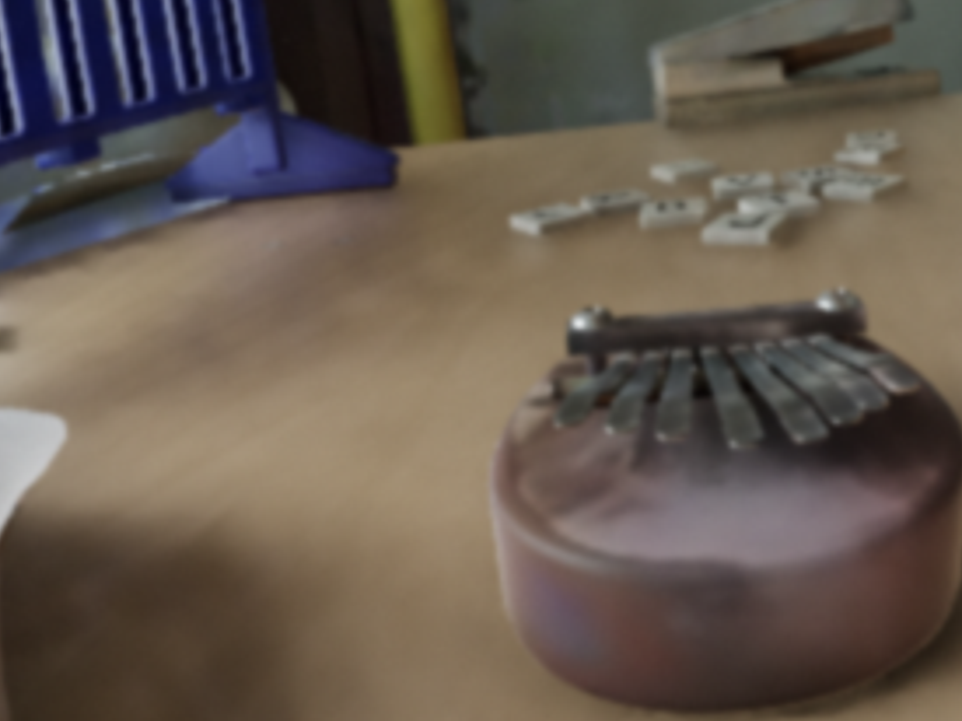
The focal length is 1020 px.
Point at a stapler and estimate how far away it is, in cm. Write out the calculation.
Pixel: (820, 26)
Opposite edges: (785, 0), (799, 111)
Size in the image = √((799 − 785)² + (111 − 0)²) = 112 px
Real size ≈ 5.1 cm
Depth = focal length × real size ÷ size in the image = 1020 × 5.1 ÷ 112 = 46.4 cm
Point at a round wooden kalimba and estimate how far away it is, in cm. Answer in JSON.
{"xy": [743, 554], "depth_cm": 8.1}
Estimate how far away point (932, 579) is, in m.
0.08
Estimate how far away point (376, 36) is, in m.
1.63
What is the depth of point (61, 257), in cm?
37.6
